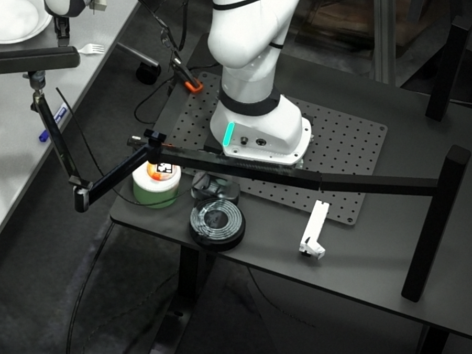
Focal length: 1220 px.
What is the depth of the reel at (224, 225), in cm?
259.2
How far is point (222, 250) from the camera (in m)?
2.565
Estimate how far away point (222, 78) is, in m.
2.588
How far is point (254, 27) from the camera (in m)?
2.383
